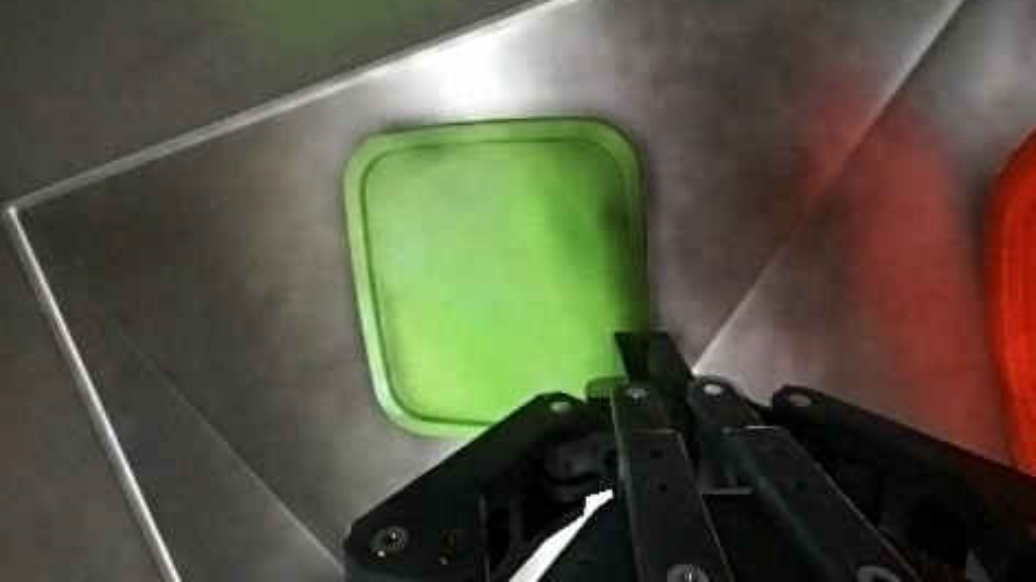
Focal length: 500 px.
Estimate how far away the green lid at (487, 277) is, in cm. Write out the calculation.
Real size ≈ 10.1 cm
Endpoints: (355, 290), (649, 263)
Apparent size = √((649 - 355)² + (290 - 263)²) = 295 px
Distance from the camera = focal length × real size / apparent size = 500 × 10.1 / 295 = 17.1 cm
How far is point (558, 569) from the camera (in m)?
0.076
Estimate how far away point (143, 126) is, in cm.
15.6
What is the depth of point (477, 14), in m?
0.146
